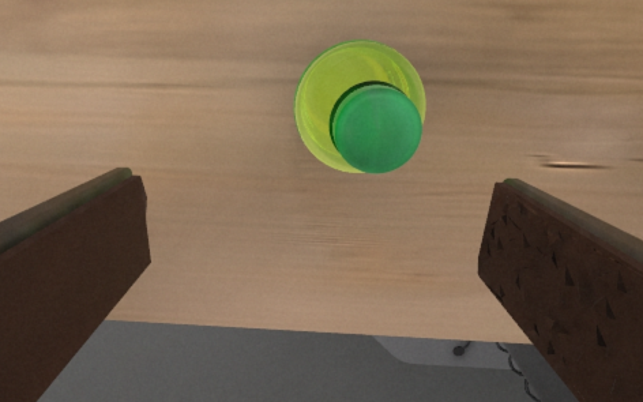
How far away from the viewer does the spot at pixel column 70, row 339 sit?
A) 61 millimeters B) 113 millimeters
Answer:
A)
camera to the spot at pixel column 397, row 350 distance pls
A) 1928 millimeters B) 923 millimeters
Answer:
B)
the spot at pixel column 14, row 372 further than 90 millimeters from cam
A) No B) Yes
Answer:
A)
